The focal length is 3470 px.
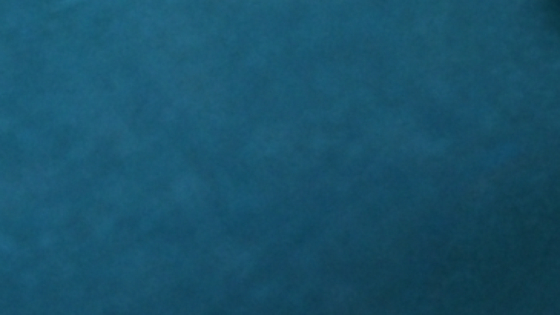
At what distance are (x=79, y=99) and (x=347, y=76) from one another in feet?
0.33

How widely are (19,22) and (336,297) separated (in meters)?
0.19

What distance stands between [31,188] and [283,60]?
0.354 feet

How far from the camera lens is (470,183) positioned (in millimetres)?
1261

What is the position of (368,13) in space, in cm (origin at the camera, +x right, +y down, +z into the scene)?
(3.4, -5.5, 132.0)

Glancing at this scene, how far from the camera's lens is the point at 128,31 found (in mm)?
1327

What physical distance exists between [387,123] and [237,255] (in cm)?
8.0

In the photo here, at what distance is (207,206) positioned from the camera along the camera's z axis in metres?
1.27

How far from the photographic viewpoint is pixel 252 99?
4.261ft

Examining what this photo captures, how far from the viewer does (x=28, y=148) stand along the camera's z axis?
1295 mm

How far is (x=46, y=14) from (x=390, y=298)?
19.7cm

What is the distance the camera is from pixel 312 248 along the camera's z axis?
4.102 feet

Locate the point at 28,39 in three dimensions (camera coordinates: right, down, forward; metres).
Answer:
(-0.097, -0.045, 1.331)

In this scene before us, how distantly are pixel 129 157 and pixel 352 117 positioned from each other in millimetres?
84

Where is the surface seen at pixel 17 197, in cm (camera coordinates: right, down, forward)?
(-9.7, 1.5, 128.1)

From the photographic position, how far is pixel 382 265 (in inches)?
48.89

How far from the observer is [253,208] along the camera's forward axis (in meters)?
1.26

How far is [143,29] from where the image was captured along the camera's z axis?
132.7 cm
